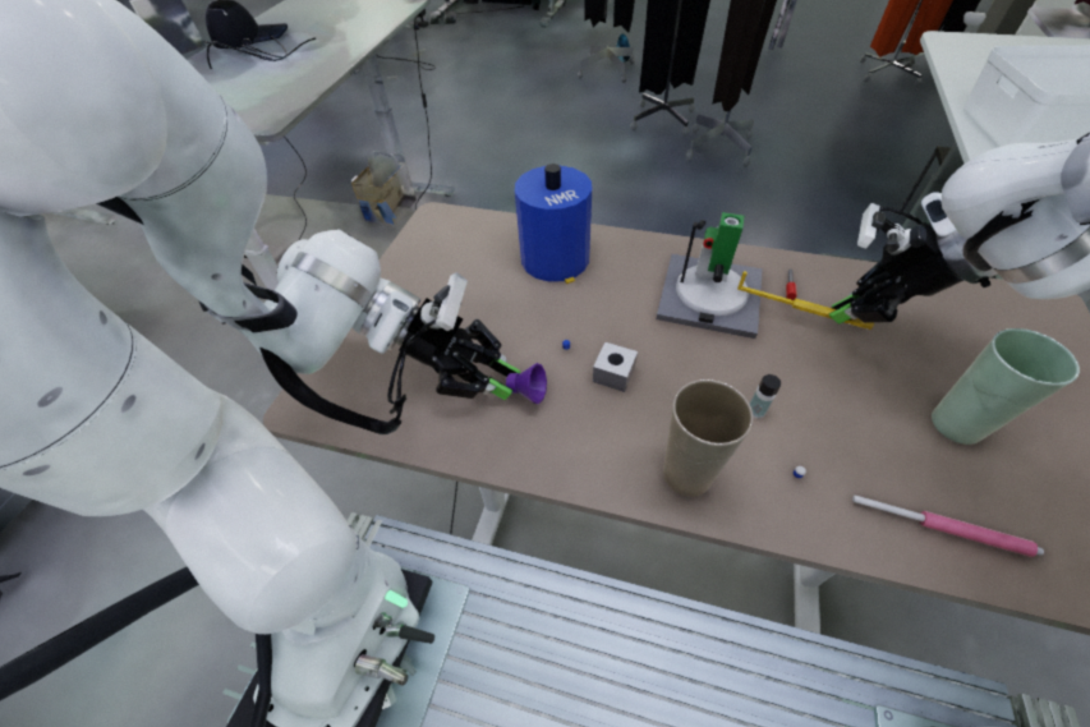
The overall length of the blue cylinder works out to 20.7 centimeters.
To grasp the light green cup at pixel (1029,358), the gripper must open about 9.2 centimeters.
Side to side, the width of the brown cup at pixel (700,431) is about 8.4 centimeters.
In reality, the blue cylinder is 12.9 centimeters wide.
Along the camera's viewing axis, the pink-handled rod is 61.9 centimeters out.
